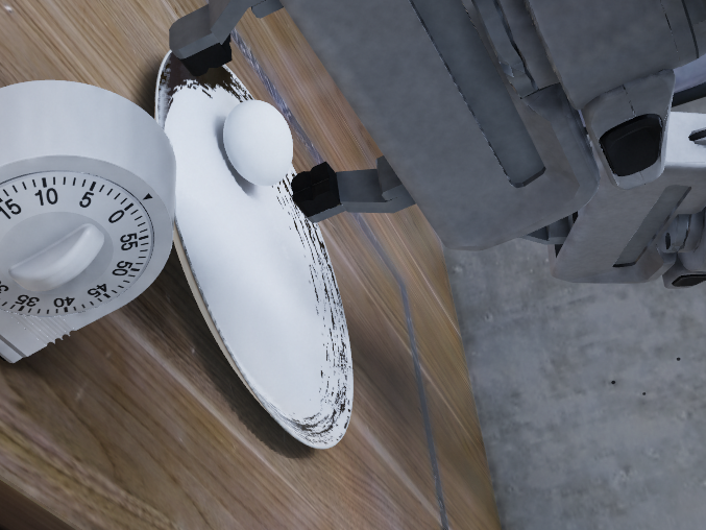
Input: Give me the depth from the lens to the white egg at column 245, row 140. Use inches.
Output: 26.8 in
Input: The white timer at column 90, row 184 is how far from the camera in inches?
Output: 13.7 in
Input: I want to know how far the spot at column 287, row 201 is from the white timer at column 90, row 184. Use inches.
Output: 16.9 in
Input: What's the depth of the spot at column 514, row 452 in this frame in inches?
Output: 47.0 in
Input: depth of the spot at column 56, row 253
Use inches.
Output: 13.9 in
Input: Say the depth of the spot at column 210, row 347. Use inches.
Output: 22.8 in
